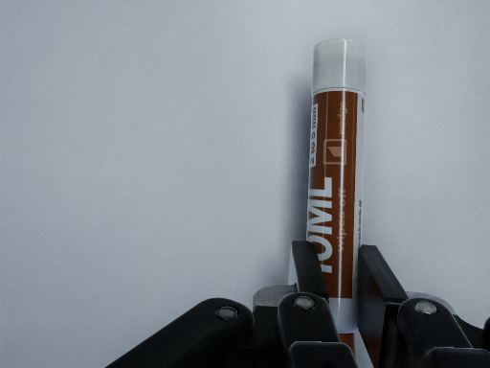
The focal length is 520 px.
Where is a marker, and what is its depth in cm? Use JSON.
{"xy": [339, 206], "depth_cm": 16.0}
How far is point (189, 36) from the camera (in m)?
0.20
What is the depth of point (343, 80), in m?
0.17
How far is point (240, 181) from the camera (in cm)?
19.3
